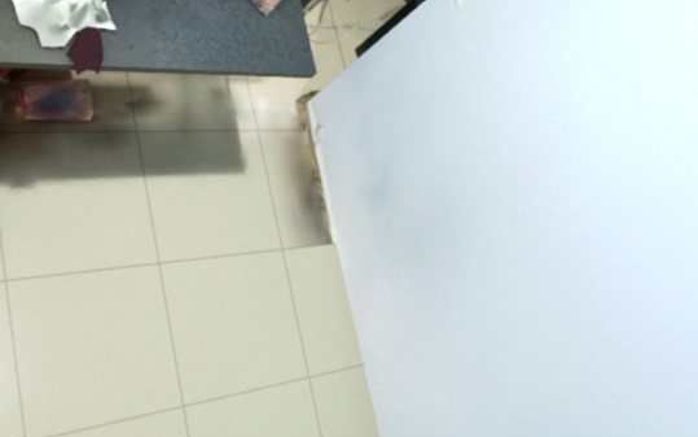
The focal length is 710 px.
what depth is the dark maroon rag at (83, 59) at
Report lengths in meters. Round it.
1.1 m.
How far would I have to move to get from the dark maroon rag at (83, 59) to the pink box at (78, 94) in a straight line in meters? Round it.
0.9 m.
By what amount is the pink box at (78, 94) deeper than the off-white cloth rag at (52, 1) in meters? Round it.
0.8 m.
